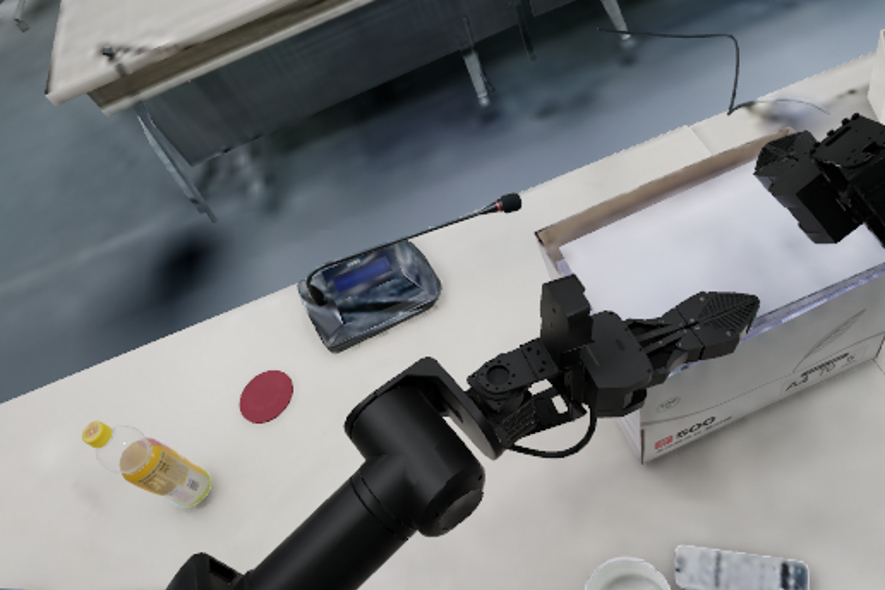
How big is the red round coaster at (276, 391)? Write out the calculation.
Physical size ≈ 9.1 cm
Edge pixels: (244, 418), (287, 375)
Size in the image = √((287 - 244)² + (418 - 375)²) = 61 px
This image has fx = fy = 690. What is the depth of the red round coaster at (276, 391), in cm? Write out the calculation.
Distance from the camera = focal length × physical size / size in the image = 690 × 9.1 / 61 = 102.9 cm
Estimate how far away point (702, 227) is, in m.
0.796
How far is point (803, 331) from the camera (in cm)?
73.4
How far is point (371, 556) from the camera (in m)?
0.575
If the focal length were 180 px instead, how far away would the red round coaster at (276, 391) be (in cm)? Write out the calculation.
Distance from the camera = focal length × physical size / size in the image = 180 × 9.1 / 61 = 26.9 cm
